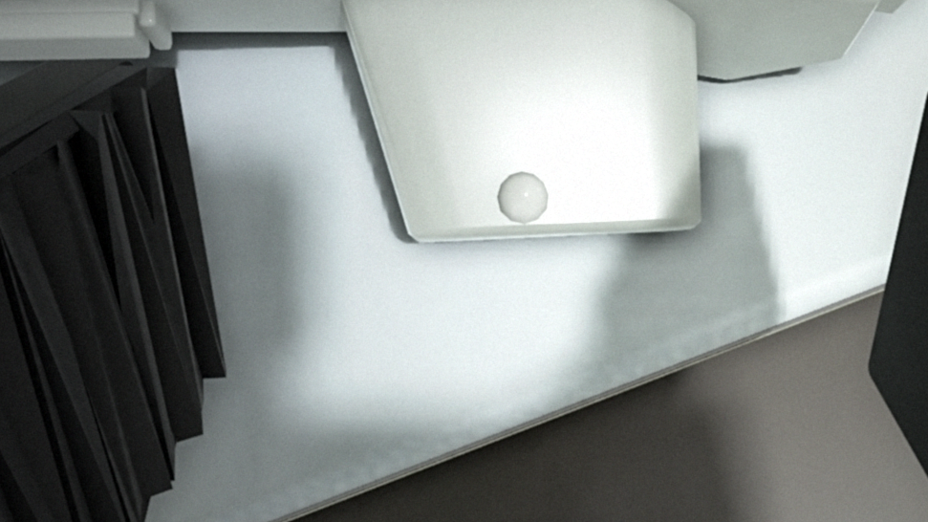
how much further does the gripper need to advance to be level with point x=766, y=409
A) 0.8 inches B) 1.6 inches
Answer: B)
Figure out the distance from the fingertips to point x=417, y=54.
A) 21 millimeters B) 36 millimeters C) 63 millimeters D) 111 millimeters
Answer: B)
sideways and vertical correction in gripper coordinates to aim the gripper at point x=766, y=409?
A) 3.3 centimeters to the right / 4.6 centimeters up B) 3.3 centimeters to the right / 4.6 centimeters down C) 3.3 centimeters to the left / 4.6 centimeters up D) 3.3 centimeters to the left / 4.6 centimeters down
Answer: B)
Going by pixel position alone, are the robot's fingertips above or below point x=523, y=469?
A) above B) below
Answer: A)
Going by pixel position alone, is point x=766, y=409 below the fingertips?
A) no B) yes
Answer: B)
